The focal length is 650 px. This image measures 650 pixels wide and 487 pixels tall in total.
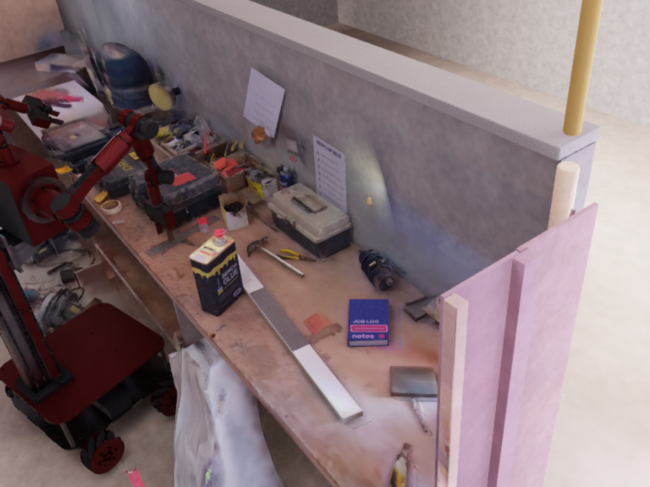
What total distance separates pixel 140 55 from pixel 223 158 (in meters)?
1.13

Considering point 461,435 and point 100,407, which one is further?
point 100,407

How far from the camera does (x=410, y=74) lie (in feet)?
6.68

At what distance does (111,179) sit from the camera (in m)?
3.07

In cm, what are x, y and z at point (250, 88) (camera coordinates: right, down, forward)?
(-31.7, -66.5, 277.4)

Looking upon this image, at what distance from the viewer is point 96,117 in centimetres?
373.3

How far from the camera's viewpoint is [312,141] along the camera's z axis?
8.559 ft

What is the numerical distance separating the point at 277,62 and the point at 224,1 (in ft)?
1.76

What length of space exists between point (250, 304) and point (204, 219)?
1.844 feet

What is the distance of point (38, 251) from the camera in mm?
4132

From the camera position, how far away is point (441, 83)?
6.444 feet

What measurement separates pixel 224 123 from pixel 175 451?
1.60m

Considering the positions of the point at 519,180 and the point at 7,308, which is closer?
the point at 519,180

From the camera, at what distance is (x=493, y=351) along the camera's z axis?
4.963ft

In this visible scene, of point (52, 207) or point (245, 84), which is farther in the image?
point (245, 84)

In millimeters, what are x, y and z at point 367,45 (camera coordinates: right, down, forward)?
(151, -700, 2285)

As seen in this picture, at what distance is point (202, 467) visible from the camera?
2.38 metres
